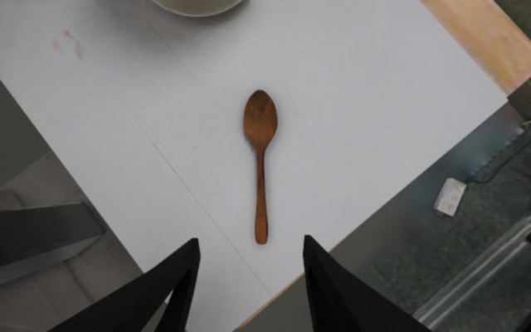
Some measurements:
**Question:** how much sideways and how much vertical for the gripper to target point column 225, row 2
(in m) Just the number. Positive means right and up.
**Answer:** -0.04, +0.15

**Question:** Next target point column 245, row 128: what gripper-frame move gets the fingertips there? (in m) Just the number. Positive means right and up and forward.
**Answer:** -0.02, +0.01, +0.19

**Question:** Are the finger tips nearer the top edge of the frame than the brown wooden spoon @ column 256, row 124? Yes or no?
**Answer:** No

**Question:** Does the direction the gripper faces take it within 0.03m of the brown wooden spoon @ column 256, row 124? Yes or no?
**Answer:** Yes

